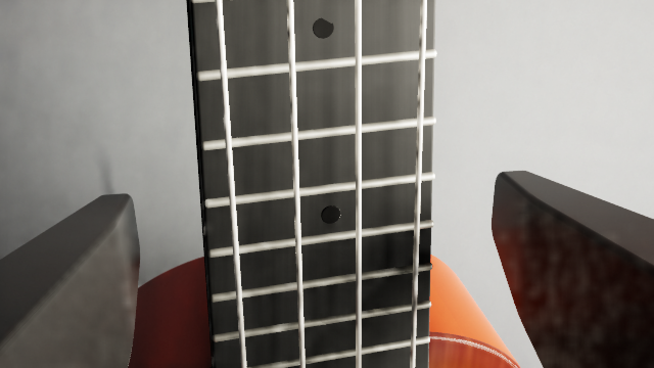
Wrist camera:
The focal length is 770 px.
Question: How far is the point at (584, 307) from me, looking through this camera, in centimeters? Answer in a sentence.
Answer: Looking through the camera, the point at (584, 307) is about 8.8 centimeters away.

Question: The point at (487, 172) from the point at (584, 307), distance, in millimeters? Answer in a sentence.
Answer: The real-world distance between the point at (487, 172) and the point at (584, 307) is approximately 113 millimeters.

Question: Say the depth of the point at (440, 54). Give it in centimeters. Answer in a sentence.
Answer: The point at (440, 54) has a depth from the camera of 19.0 centimeters.

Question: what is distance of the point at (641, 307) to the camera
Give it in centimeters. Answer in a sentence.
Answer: The distance from the camera to the point at (641, 307) is 7.7 centimeters.

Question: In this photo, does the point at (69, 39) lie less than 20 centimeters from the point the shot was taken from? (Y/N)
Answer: Y.

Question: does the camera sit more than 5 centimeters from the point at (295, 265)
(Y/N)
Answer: Y.

